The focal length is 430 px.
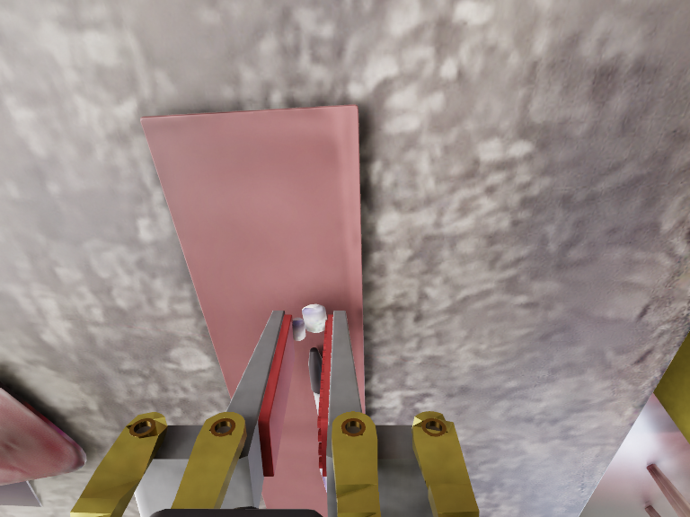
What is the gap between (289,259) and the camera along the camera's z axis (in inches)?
6.57

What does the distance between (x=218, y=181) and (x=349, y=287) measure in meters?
0.065

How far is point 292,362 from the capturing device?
167 mm

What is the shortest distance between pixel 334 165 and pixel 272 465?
94mm

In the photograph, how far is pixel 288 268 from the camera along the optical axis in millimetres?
170

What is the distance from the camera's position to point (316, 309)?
0.532ft

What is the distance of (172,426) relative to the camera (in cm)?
11.2

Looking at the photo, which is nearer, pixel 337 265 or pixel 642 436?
pixel 337 265

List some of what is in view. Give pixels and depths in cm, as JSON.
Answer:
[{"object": "small white block", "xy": [315, 318], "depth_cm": 16.2}]

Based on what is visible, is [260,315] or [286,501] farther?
[286,501]

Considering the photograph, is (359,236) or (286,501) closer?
(359,236)

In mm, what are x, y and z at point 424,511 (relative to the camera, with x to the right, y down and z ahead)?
(20, 65, 110)

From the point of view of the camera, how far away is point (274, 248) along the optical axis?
0.164m

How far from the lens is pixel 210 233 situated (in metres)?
0.160

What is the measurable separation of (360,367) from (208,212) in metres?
0.102

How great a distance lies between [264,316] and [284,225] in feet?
0.155

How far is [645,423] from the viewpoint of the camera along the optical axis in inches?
62.15

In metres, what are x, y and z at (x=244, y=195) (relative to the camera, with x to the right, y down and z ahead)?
(-0.035, -0.022, 0.150)
